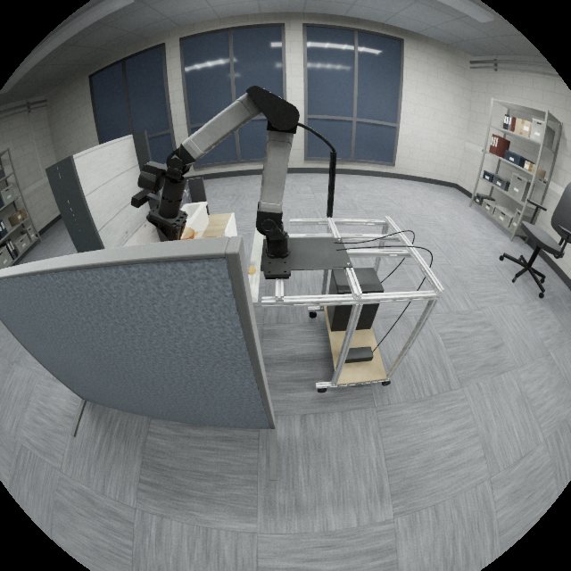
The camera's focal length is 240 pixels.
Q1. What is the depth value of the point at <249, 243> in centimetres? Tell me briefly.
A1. Somewhere near 190.5 cm.

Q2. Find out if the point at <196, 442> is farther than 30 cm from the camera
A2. Yes

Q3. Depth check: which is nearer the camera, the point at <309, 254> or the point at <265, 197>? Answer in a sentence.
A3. The point at <265, 197> is closest.

